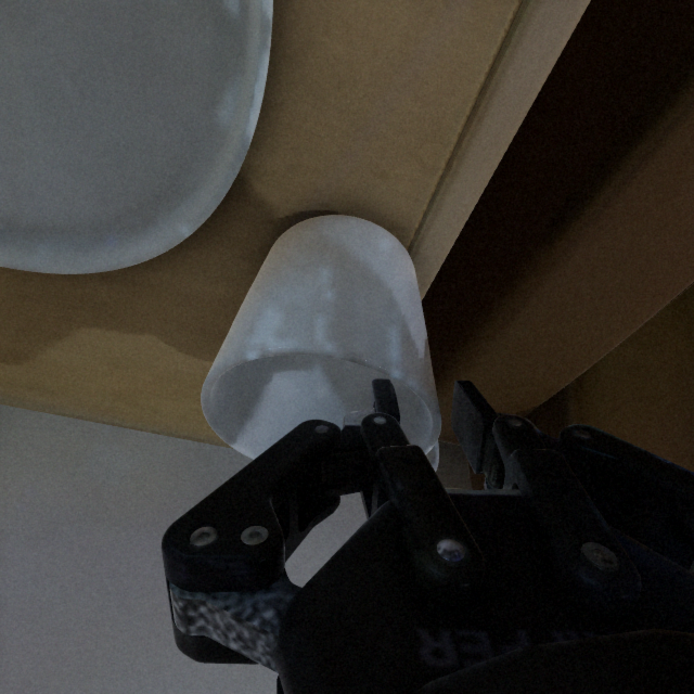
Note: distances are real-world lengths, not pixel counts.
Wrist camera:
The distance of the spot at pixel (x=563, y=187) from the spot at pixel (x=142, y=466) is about 0.574 m.
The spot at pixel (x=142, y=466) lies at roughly 0.540 m from the camera.
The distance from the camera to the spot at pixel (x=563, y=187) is 0.242 m.
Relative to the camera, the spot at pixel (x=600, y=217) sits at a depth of 0.227 m.
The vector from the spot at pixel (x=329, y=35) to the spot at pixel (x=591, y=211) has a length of 0.174 m.
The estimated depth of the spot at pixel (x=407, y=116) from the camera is 0.159 m.
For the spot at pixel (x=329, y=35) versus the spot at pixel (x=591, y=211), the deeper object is the spot at pixel (x=591, y=211).
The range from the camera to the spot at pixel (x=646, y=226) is 0.228 m.
